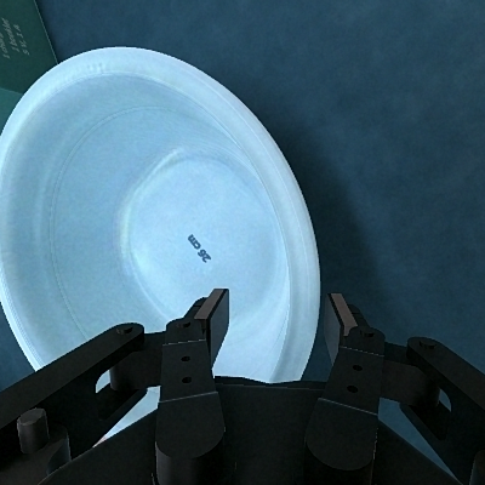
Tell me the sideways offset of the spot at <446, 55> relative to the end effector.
right by 103 millimetres
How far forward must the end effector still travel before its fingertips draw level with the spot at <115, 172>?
about 127 millimetres
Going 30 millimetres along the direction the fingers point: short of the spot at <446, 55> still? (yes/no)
yes
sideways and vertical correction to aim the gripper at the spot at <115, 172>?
left by 142 millimetres and up by 69 millimetres
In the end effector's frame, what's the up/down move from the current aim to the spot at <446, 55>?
up by 138 millimetres
